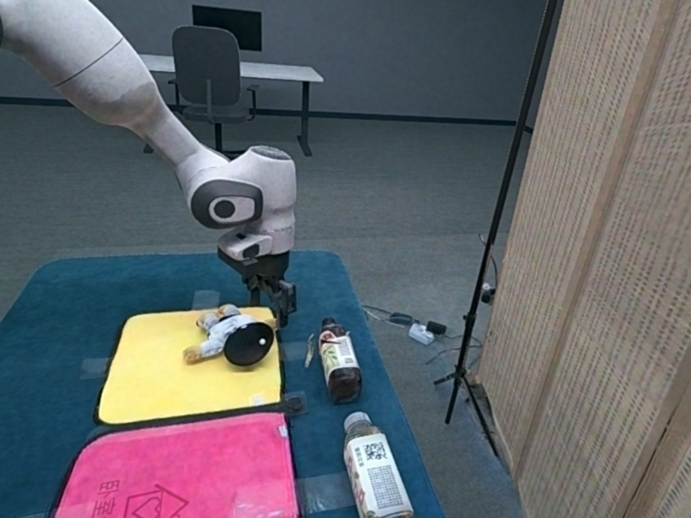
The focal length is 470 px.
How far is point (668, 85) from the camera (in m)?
0.919
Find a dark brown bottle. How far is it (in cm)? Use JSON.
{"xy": [334, 363], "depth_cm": 82.3}
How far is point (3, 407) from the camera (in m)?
0.734
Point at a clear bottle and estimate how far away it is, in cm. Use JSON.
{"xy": [371, 455], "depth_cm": 65.7}
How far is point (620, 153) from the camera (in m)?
1.100
